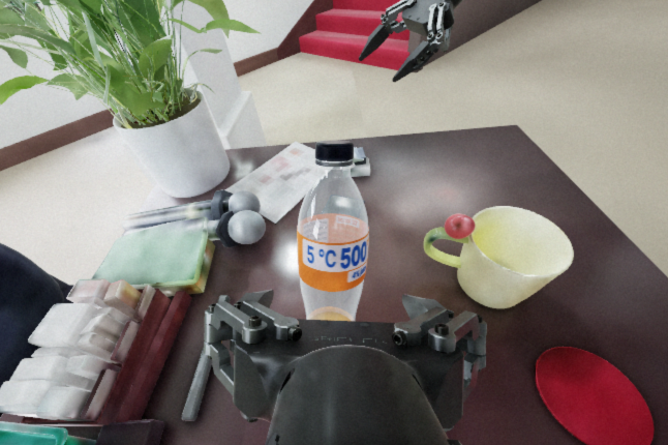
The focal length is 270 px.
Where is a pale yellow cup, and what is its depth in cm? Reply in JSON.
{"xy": [520, 237], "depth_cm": 32.7}
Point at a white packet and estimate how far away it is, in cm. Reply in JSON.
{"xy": [77, 295], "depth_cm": 32.5}
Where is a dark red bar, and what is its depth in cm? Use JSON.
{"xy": [140, 369], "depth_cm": 31.0}
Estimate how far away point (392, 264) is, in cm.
38.7
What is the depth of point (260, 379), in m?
0.096
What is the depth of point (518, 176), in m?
0.475
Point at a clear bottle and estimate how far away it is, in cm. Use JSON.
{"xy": [320, 244], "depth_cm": 21.1}
